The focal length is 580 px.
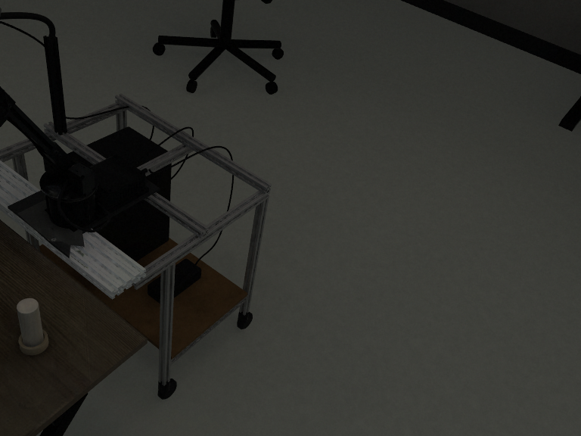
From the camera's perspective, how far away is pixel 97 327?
951 millimetres

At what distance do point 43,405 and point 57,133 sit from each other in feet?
2.321

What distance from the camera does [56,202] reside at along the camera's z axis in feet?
3.530

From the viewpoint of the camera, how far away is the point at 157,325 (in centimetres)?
142.0

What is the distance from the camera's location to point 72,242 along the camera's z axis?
1087mm

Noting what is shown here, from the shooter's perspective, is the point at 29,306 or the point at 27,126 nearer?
the point at 29,306

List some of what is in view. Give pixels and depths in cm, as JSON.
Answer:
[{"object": "tall thick wooden cylinder", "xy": [33, 335], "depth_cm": 87.5}]

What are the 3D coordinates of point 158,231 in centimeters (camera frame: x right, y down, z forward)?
(-35.4, 3.6, 156.9)

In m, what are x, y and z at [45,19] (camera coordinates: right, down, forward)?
(-0.486, -0.394, 1.161)

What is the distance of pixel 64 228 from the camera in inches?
43.71

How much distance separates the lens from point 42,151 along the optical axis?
3.270ft

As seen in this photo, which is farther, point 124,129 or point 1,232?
point 124,129

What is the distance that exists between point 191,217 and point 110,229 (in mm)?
302

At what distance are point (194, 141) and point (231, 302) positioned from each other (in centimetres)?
42.0

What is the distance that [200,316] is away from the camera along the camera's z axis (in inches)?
57.48

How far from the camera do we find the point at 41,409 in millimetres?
831

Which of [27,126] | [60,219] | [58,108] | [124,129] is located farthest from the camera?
[124,129]

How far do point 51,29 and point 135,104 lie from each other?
1.076ft
